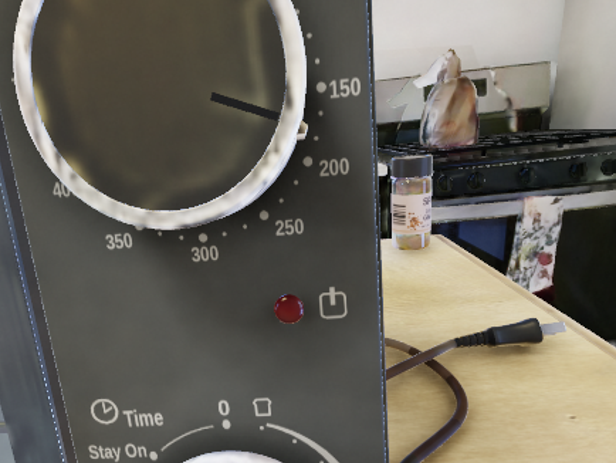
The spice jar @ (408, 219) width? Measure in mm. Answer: Maybe 42 mm.
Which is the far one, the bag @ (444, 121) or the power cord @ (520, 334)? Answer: I'd go with the bag.
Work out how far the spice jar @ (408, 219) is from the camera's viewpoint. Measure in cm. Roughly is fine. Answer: 48 cm, roughly.
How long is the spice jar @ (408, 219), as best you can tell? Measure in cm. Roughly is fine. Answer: Probably 10 cm.
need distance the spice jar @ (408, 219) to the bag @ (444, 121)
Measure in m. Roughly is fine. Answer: That's roughly 1.04 m.
